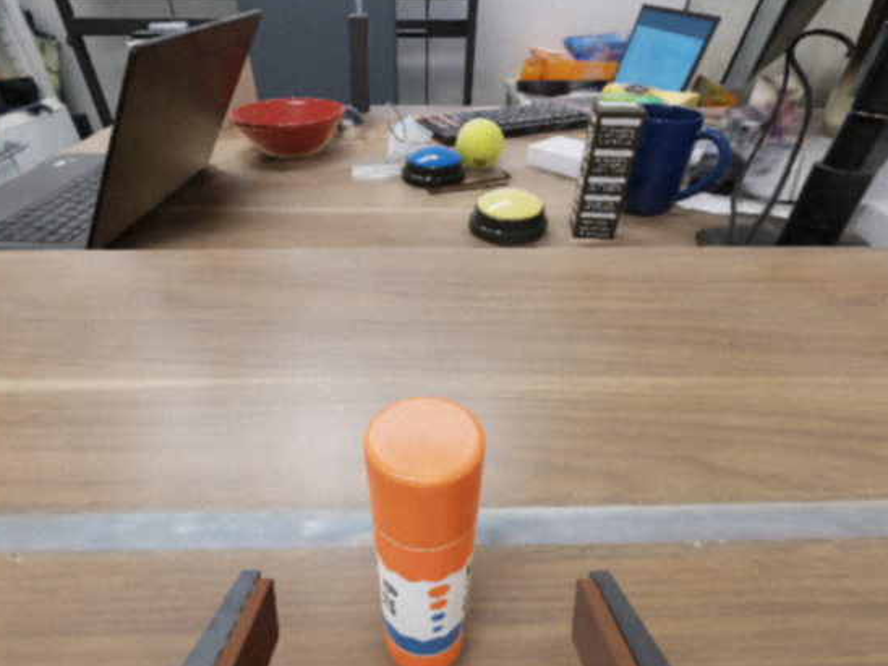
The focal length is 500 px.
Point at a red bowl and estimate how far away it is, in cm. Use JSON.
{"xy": [271, 119], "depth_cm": 80.8}
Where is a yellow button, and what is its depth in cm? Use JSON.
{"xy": [506, 216], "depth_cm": 51.7}
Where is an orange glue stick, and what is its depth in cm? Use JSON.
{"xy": [428, 589], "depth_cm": 12.9}
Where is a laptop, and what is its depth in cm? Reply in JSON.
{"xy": [166, 130], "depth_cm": 52.1}
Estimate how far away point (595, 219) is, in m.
0.527
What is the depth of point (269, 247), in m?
0.531
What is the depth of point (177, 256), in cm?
40.2
